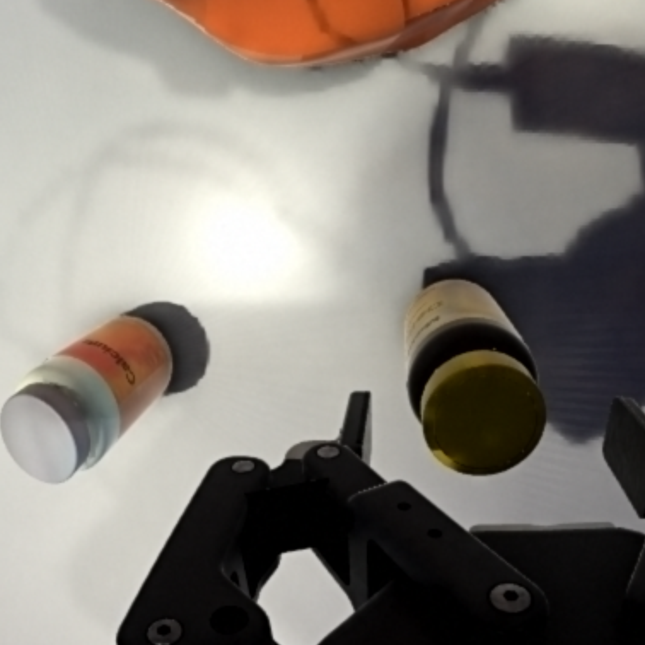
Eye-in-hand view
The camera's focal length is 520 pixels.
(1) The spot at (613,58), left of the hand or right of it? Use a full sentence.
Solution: With the gripper as reference, the spot at (613,58) sits to the right.
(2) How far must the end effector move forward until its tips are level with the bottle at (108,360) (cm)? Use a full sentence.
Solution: Projected onto the approach axis, the distance from the fingertips to the bottle at (108,360) comes to 4.2cm.
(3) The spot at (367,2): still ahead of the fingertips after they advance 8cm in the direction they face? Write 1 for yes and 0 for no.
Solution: 0
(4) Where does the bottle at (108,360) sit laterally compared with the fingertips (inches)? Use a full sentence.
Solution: Measured left/right from the fingertips, the bottle at (108,360) sits 6.3in to the left.
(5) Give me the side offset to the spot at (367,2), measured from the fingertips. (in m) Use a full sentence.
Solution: The arm's lateral step to align the jaws with the spot at (367,2) is 0.041m to the left.
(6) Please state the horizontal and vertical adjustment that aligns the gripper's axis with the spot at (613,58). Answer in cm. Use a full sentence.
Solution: To line the gripper up with the spot at (613,58) in its own frame, it should move 7.3cm to the right and 14.0cm up.
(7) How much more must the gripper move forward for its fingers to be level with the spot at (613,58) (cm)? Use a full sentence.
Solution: Counting only the direction the gripper points, the spot at (613,58) is ahead of the jaw tips by 9.9cm.
